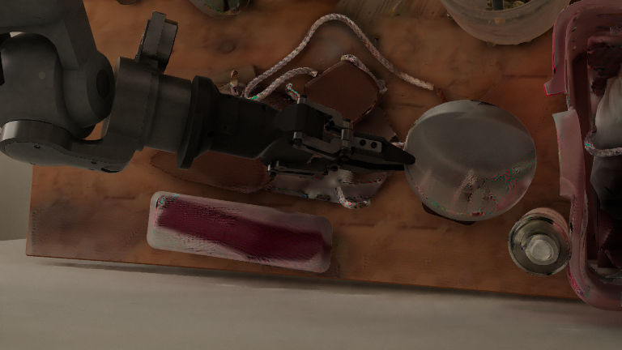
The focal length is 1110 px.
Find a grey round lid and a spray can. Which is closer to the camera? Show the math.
Grey round lid: at (466, 137), depth ≈ 96.1 cm
Spray can: at (529, 243), depth ≈ 87.3 cm
Comparison: 87.3 < 96.1
Answer: spray can
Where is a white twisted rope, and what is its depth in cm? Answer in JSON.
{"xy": [324, 19], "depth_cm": 107.9}
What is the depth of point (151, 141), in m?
0.892
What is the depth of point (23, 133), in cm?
84.0
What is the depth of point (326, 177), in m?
1.086
